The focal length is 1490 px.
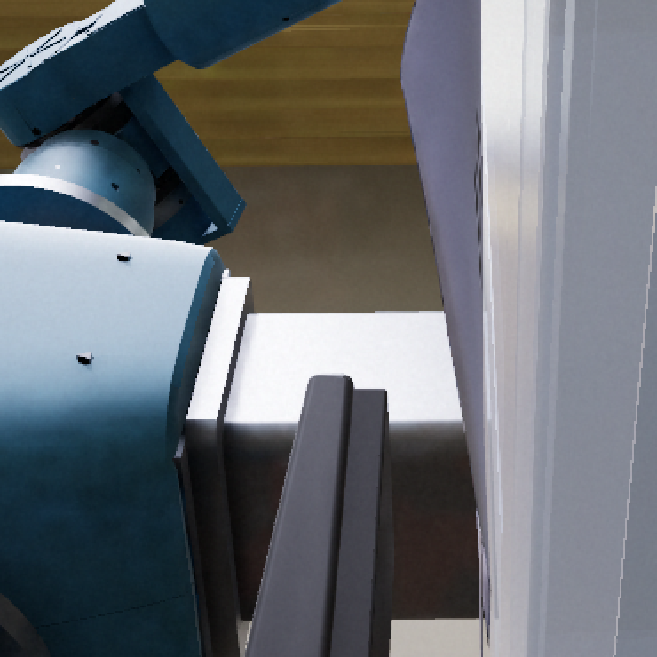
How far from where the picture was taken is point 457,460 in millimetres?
708

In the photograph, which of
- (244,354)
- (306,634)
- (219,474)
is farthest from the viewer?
(244,354)

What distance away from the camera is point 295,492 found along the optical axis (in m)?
0.123

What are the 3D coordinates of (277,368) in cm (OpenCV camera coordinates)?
(-2.5, 2.0, 75.7)

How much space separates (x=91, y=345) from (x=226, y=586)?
13.6cm

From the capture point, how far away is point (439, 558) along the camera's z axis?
0.739m

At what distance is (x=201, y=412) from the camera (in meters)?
0.703

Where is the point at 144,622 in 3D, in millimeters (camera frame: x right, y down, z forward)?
(-86, 138, 707)

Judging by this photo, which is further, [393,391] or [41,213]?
[41,213]

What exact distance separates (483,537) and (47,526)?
476 mm

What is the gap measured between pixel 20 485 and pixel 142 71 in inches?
18.15

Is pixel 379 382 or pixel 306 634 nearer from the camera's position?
pixel 306 634

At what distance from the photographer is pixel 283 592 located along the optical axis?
0.375 ft

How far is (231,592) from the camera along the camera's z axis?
74.1cm

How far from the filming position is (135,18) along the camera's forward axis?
1.032m

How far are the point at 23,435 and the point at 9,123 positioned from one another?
465 millimetres

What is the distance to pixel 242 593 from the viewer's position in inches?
29.86
